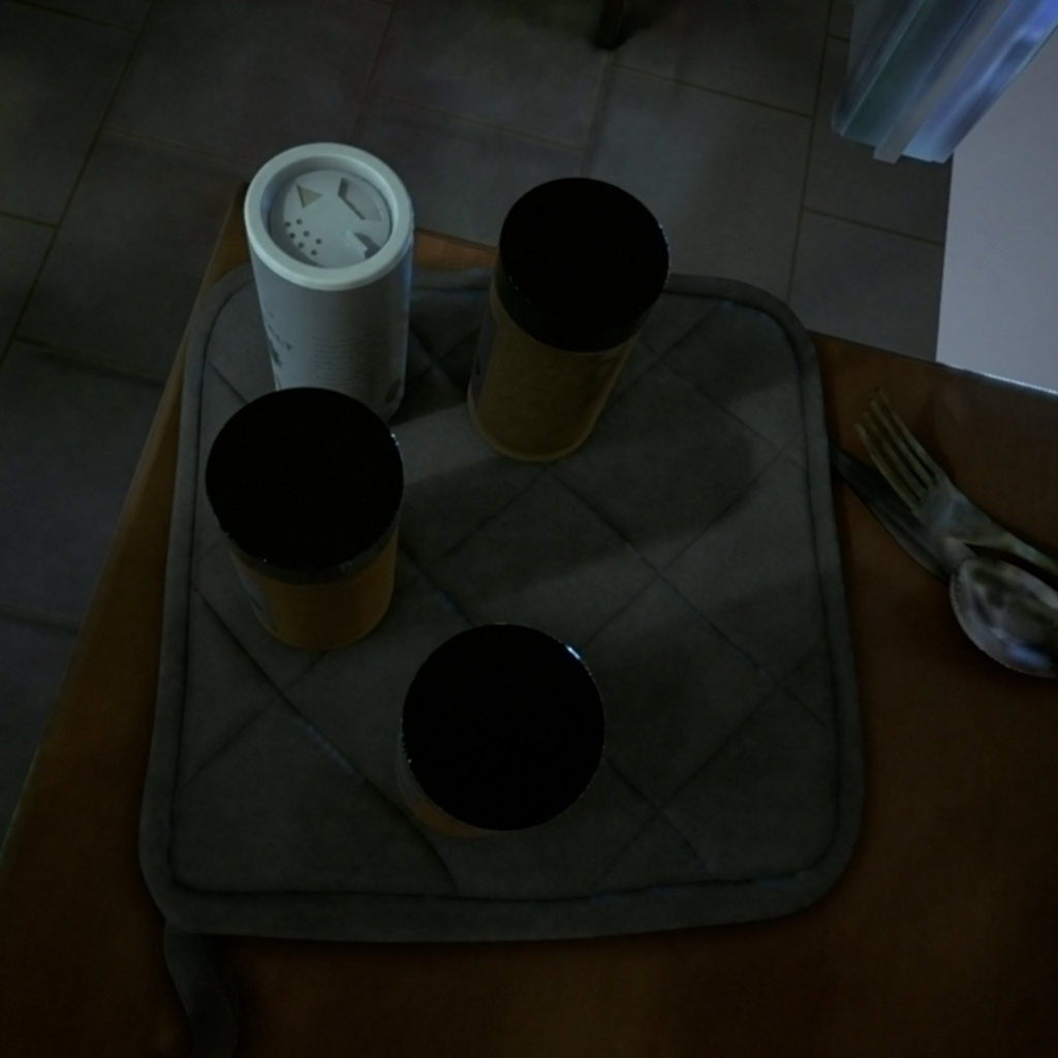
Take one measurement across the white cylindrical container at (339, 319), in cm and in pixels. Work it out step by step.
Real span ≈ 3.9 cm
Opposite edges: (255, 276), (410, 285)
Apparent span = √((410 − 255)² + (285 − 276)²) = 155 px
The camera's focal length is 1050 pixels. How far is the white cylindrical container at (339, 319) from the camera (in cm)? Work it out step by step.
Distance from the camera = focal length × real span ÷ apparent span = 1050 × 3.9 ÷ 155 = 26.4 cm
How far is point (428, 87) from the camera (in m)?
1.462
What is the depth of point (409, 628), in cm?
32.0
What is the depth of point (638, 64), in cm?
152.3
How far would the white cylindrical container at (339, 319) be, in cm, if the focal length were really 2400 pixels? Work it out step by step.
Distance from the camera = focal length × real span ÷ apparent span = 2400 × 3.9 ÷ 155 = 60.4 cm
